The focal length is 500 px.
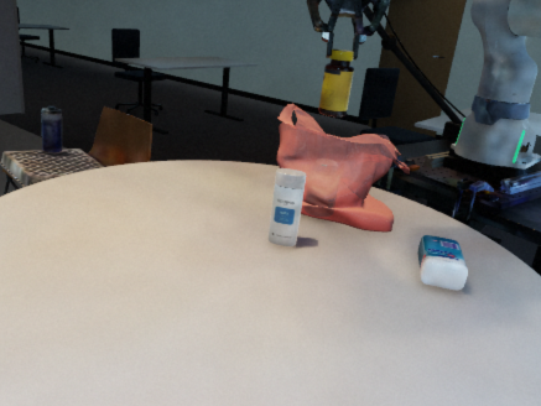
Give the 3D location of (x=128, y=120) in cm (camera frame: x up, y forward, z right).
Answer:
(33.3, 199.2, -57.8)

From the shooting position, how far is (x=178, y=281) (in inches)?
25.81

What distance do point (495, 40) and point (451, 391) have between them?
0.870 metres

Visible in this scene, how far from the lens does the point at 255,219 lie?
0.862 meters

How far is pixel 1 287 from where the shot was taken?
1.954ft

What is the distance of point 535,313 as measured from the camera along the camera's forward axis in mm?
688

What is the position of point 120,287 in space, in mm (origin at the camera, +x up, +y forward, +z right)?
(-108, 626, -191)

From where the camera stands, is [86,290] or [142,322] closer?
[142,322]

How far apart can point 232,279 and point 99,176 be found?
0.434 meters

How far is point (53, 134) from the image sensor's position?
1.923 metres

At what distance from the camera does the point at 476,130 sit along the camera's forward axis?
1.178 meters

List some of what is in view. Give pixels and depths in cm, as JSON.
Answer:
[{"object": "blue water bottle", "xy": [56, 138], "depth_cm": 193.3}, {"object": "plastic bag", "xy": [352, 204], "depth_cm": 87.1}, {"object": "small bottle", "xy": [285, 198], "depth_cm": 75.1}]

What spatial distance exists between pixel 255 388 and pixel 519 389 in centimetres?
28.2

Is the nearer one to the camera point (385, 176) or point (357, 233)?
point (357, 233)

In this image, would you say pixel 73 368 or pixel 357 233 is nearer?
pixel 73 368

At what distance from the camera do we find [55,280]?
62.4 cm

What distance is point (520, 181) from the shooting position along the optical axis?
1.130 m

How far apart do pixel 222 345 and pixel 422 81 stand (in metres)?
1.274
